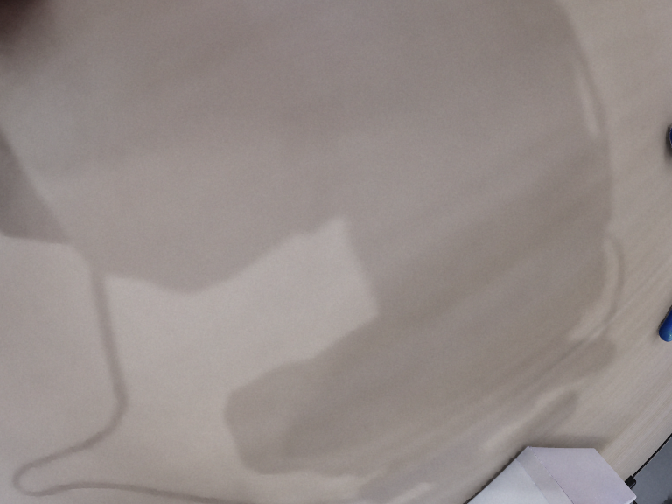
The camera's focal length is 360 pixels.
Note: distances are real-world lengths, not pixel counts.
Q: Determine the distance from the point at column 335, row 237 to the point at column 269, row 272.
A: roughly 0.013 meters
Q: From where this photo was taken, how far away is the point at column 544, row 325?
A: roughly 0.089 meters
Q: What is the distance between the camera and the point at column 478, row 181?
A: roughly 0.066 meters
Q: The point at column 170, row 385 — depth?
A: roughly 0.064 meters
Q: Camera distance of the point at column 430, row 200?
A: roughly 0.064 meters
